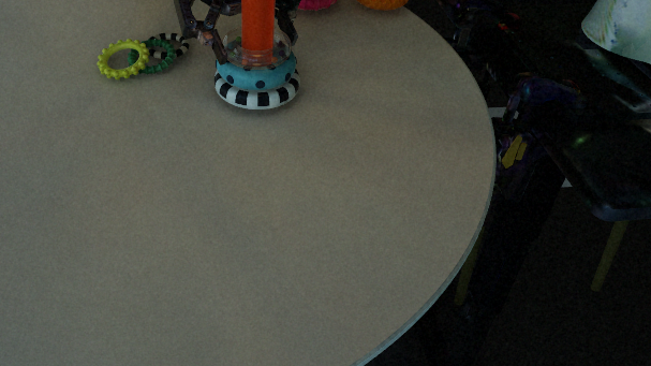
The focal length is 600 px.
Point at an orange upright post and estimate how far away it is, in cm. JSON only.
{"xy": [255, 35], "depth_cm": 68.1}
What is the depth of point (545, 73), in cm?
85.9
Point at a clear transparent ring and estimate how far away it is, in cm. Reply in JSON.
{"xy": [245, 59], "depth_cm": 67.6}
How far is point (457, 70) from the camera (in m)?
0.795
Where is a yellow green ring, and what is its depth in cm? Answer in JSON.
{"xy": [127, 74], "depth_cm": 74.8}
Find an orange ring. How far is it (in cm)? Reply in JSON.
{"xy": [391, 0], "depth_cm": 91.2}
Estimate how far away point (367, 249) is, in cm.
54.9
